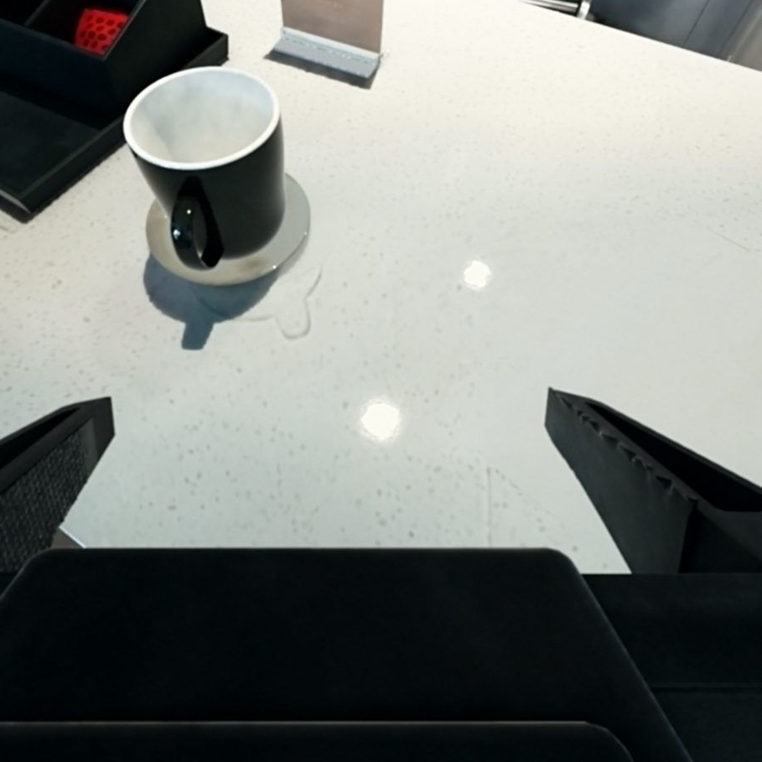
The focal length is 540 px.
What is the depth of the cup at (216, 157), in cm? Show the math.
True span ~ 11.6 cm
Endpoints: (184, 71), (252, 255)
Span in pixels = sqrt((252 - 184)**2 + (255 - 71)**2) = 196 px
Distance from the camera = focal length * true span / span in pixels = 540 * 11.6 / 196 = 32.0 cm
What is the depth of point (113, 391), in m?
0.33
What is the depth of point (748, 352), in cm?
33.2
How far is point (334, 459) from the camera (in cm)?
30.3
